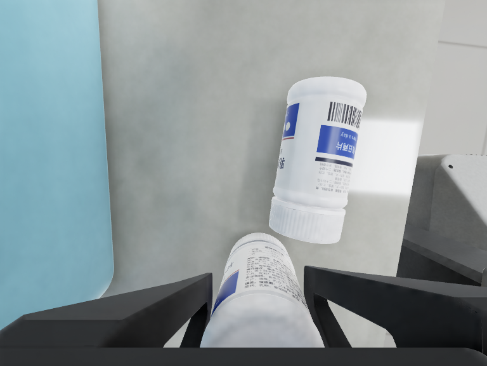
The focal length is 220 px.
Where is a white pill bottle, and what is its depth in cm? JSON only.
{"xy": [337, 117], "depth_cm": 11.1}
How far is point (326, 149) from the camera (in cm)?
11.3
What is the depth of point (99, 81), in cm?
14.9
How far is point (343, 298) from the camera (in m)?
0.066
